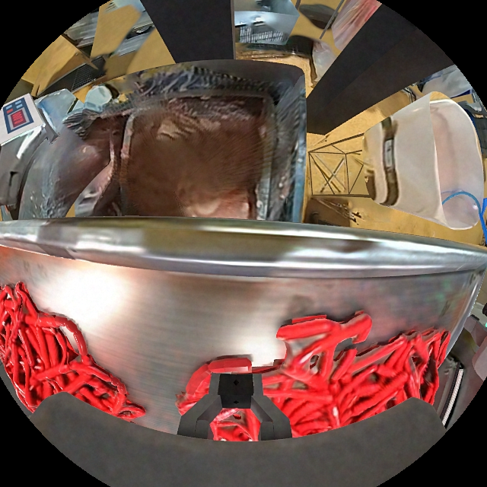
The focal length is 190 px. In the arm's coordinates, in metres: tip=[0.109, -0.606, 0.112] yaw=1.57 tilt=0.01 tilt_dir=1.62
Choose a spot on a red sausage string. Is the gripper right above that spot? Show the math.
Red sausage string: pixel (236, 363)
Spot straight below the gripper: (238, 313)
Gap right in the image ≈ -0.002 m
Gap up in the image ≈ -0.059 m
Image right, in the arm's axes = (cos(yaw), sin(yaw)) = (cos(1.57), sin(1.57)) = (0.001, 1.000)
Image up, in the arm's axes = (-sin(yaw), cos(yaw)) = (-1.000, 0.001)
Move = gap right × image right + gap up × image up = -0.002 × (0.001, 1.000) + (-0.059) × (-1.000, 0.001) = (0.059, -0.002) m
Target = tip + move = (0.109, -0.606) + (0.059, -0.002) = (0.168, -0.608) m
Distance to move = √(0.059² + (-0.002)²) = 0.059 m
Lined up (within 0.02 m)? 0.059 ≥ 0.02, so no
